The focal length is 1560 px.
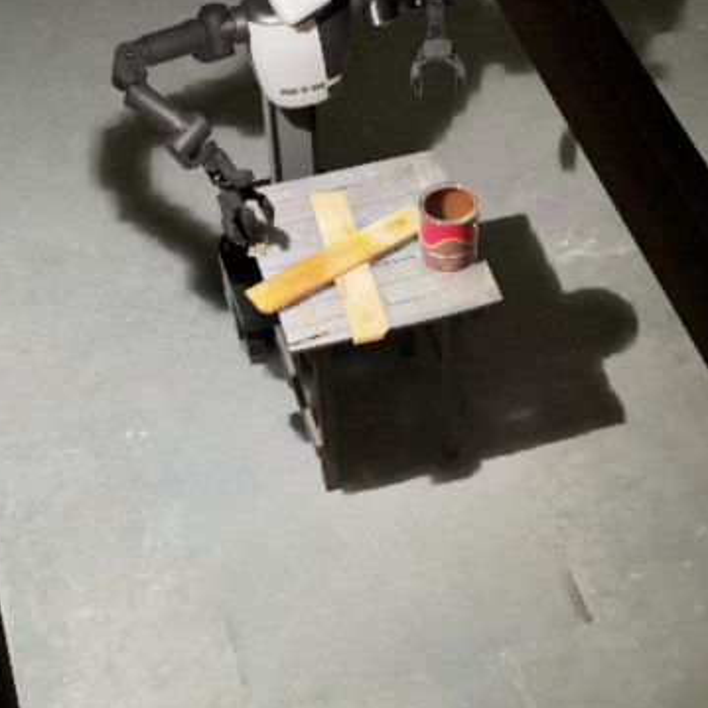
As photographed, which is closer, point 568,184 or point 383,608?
point 383,608

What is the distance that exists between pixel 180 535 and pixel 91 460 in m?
0.422

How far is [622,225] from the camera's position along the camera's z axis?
5.603 meters

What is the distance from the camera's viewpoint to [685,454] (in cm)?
494.8

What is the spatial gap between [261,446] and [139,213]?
1166mm

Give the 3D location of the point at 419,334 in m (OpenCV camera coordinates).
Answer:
(0.221, -0.067, 5.307)

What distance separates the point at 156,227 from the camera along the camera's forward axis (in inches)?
223.20

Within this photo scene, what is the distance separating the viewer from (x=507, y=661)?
14.761ft

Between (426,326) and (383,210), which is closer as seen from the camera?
(383,210)

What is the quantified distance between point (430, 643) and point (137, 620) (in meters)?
0.875

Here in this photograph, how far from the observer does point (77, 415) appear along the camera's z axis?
5.134 m

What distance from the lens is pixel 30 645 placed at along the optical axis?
4.591m

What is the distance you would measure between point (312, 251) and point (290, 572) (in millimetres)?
995

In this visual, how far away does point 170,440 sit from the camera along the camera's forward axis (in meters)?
5.054

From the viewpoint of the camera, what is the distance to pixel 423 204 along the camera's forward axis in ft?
14.095

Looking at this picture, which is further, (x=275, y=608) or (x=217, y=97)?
(x=217, y=97)

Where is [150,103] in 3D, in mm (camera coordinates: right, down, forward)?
(-530, -654, 4117)

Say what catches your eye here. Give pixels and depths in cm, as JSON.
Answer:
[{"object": "varnish can", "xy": [442, 227], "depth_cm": 424.4}, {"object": "wooden plank", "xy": [292, 279], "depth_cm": 432.7}]
